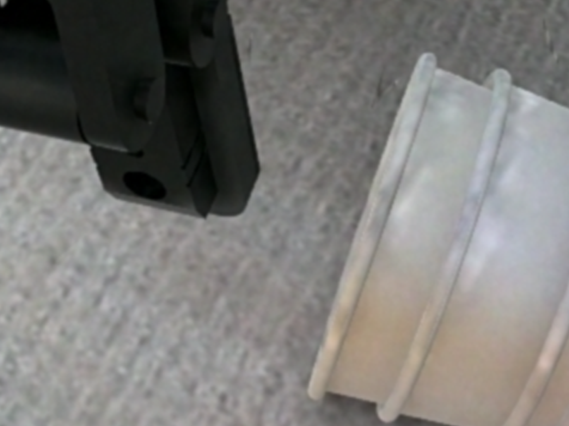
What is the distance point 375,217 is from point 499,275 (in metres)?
0.024

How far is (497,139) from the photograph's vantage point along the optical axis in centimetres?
23.4

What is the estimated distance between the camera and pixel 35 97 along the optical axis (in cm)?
13.2

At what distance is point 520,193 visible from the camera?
233mm

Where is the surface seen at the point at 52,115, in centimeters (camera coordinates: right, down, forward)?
(-2.4, -1.0, 13.2)

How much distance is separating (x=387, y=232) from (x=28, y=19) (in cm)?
10.9

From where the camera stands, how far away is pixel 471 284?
230 millimetres

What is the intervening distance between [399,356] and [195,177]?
8.3cm

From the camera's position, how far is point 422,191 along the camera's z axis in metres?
0.234

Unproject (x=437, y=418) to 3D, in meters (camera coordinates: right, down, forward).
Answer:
(0.029, 0.040, 0.253)

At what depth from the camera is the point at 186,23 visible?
14.3cm

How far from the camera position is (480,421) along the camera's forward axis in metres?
0.249

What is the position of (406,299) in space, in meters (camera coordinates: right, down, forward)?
(0.022, 0.016, 0.234)

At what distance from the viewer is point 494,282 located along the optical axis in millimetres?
230

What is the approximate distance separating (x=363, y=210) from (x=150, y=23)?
175mm

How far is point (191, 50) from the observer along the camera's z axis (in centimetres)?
14.6
